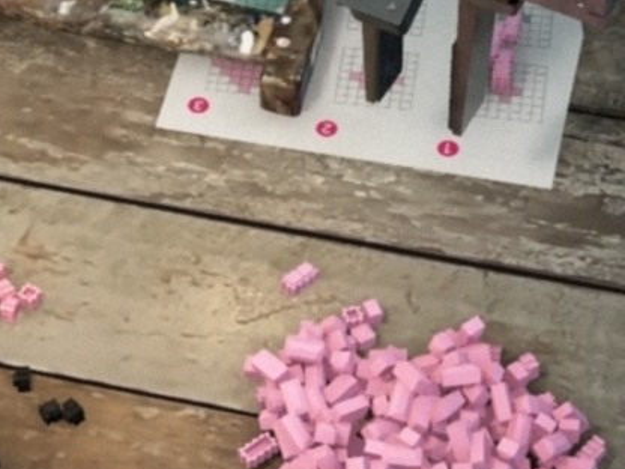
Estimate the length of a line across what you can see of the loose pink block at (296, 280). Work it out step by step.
Real span ≈ 1.5 cm
Edges: (285, 288), (314, 269)
Span in the image = sqrt((314 - 285)^2 + (288 - 269)^2) = 35 px
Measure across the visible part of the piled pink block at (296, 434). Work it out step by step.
Real span ≈ 1.5 cm
Edges: (284, 416), (306, 449)
Span in the image = sqrt((306 - 284)^2 + (449 - 416)^2) = 40 px
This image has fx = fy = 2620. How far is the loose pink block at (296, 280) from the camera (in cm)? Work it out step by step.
Depth = focal length * real span / span in the image = 2620 * 1.5 / 35 = 112.3 cm
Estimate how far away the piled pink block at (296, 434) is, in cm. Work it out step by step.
Depth = focal length * real span / span in the image = 2620 * 1.5 / 40 = 98.2 cm
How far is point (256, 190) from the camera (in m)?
1.139
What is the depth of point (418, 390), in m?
1.028
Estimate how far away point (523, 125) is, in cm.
115.8
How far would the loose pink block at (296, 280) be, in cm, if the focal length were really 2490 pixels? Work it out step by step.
Depth = focal length * real span / span in the image = 2490 * 1.5 / 35 = 106.7 cm
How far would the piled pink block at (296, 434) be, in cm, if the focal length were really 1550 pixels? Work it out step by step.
Depth = focal length * real span / span in the image = 1550 * 1.5 / 40 = 58.1 cm
